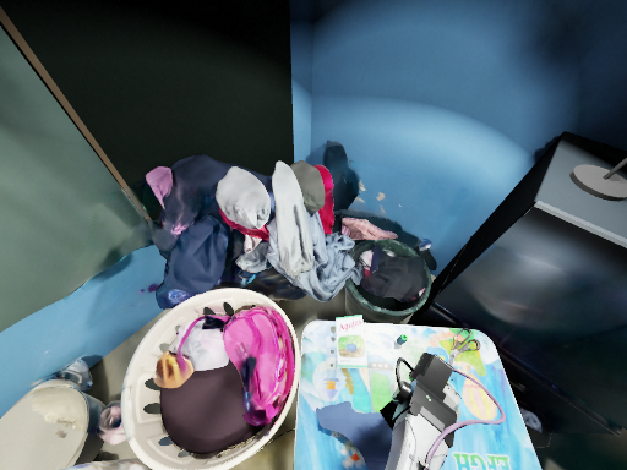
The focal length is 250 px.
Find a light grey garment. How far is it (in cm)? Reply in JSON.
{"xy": [288, 234], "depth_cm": 80.4}
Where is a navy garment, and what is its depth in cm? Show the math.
Location: (190, 263)
Endpoints: (169, 253), (220, 278)
Apparent size = √((220 − 169)² + (278 − 253)²) = 57 px
Real size ≈ 17.8 cm
Depth = focal length × real size ÷ apparent size = 250 × 17.8 ÷ 57 = 78.1 cm
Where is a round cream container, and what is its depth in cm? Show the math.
Location: (71, 421)
Endpoints: (16, 405), (101, 447)
Apparent size = √((101 − 16)² + (447 − 405)²) = 95 px
Real size ≈ 34.4 cm
Depth = focal length × real size ÷ apparent size = 250 × 34.4 ÷ 95 = 90.5 cm
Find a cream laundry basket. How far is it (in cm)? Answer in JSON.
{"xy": [158, 458], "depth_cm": 57.2}
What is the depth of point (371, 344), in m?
0.761
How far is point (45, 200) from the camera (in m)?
0.677
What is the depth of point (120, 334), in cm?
120.8
